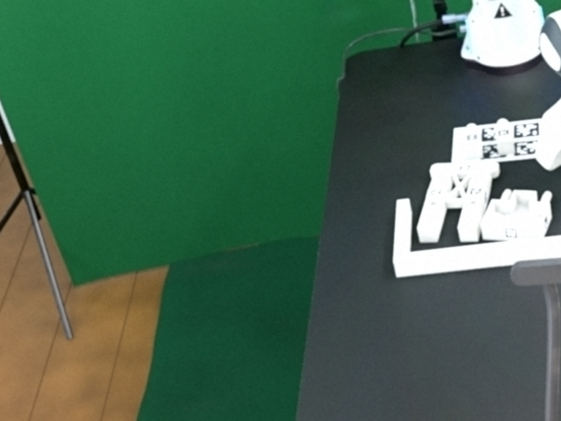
Estimate the distance from the camera to the white block near (470, 147). (Unit: meters)
2.45
Less than 1.2m from the camera: is that where the white angular tray near (530, 225) is?
No.
Checking: how far is the white angular tray near (530, 225) from point (502, 258)? (Unit: meters)
0.10
How far back from the lens is point (410, 419)? (Unit: meters)
1.95
Which of these two is further from the camera: point (193, 122), point (502, 258)?
point (193, 122)
need distance point (416, 109) to the white block near (470, 147)
(Unit: meters)
0.24
depth from camera for point (535, 230)
(Unit: meters)
2.21
